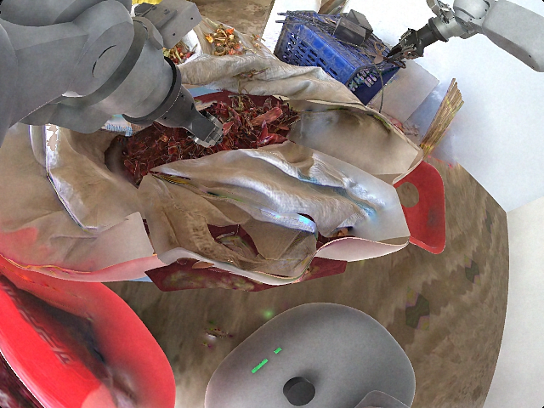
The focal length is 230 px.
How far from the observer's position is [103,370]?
0.720 ft

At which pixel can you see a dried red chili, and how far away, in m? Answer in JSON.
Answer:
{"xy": [255, 121], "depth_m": 0.401}

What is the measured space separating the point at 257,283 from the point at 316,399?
1.034 ft

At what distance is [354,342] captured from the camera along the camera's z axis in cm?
44.4

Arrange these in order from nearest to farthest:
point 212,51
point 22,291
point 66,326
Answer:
1. point 22,291
2. point 66,326
3. point 212,51

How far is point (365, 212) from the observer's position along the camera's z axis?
0.326m

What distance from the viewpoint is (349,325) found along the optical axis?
46.5cm

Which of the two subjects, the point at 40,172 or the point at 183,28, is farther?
the point at 40,172

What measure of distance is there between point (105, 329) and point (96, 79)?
16.42 inches

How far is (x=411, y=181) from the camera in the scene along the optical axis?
100.8 cm

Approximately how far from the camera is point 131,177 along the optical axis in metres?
0.363

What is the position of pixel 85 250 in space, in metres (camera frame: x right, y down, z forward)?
(-0.219, 0.054, 0.209)

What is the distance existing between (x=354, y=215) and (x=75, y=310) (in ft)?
1.566

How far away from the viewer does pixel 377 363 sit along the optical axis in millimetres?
435

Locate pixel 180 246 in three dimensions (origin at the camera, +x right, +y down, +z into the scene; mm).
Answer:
(-111, 51, 265)

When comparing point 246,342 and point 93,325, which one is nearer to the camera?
point 93,325

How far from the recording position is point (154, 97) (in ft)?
0.529

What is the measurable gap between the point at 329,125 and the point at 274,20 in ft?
2.587
